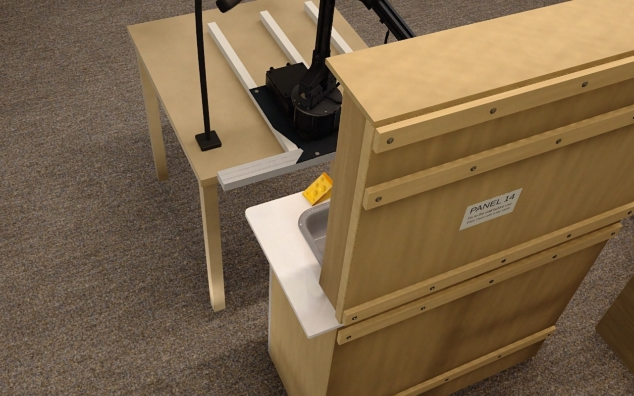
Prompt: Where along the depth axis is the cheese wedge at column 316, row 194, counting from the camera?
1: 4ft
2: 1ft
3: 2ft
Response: 1

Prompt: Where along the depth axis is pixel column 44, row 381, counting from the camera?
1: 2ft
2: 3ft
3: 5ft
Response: 3

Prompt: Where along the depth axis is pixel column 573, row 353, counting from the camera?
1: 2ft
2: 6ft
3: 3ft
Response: 2

